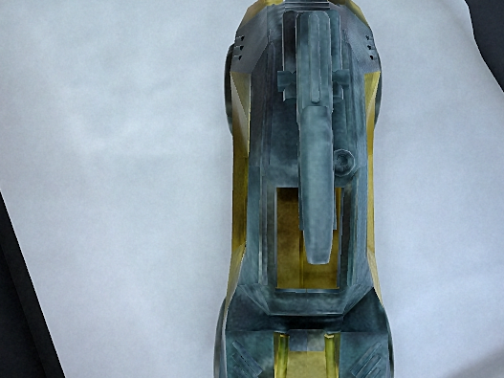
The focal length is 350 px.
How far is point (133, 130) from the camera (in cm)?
18.1
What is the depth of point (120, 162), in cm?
17.8
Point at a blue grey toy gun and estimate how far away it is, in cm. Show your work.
Location: (305, 56)
Edge pixels: (313, 10), (313, 263)
Size in pixels = 263 - 10 = 253 px
Physical size ≈ 5.7 cm
Distance from the camera = focal length · physical size / size in pixels = 350 · 5.7 / 253 = 7.9 cm
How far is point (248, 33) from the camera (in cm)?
12.4
